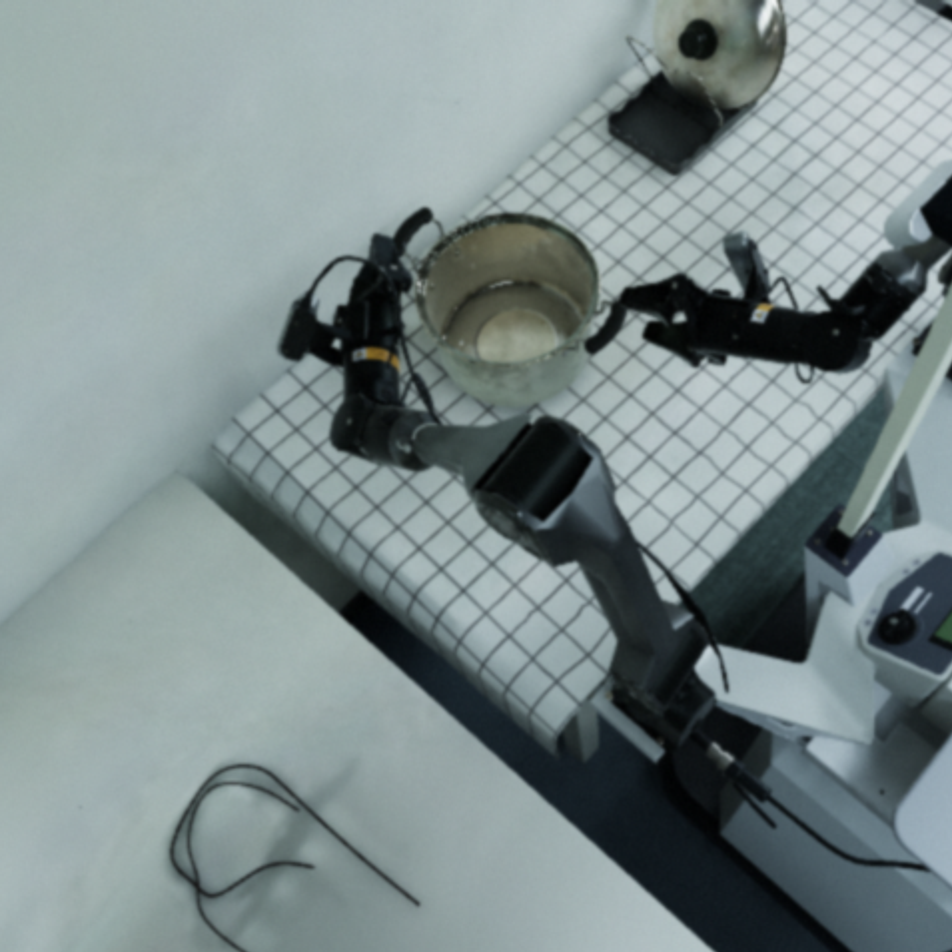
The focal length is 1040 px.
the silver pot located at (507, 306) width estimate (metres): 0.2
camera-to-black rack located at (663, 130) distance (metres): 1.5
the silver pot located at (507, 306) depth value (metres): 1.4
